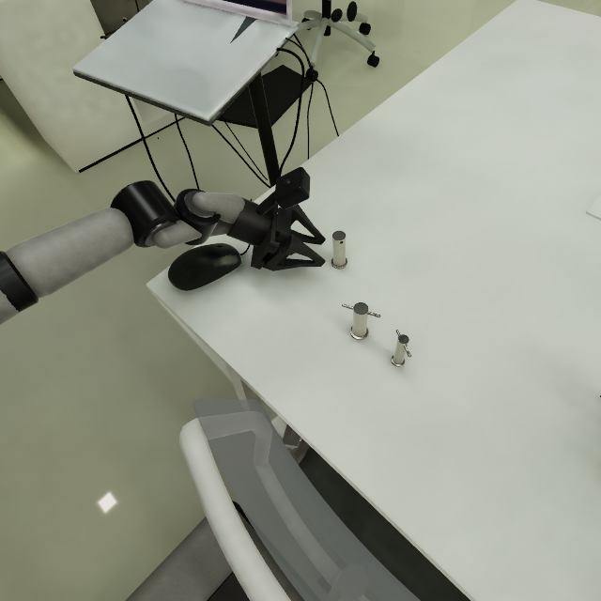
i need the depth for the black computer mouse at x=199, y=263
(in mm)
Approx. 640 mm.
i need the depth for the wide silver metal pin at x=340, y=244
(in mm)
Approx. 615 mm.
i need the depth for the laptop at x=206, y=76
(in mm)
Approx. 685 mm.
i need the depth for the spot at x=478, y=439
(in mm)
Approx. 507 mm.
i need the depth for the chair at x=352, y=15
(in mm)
Approx. 1906 mm.
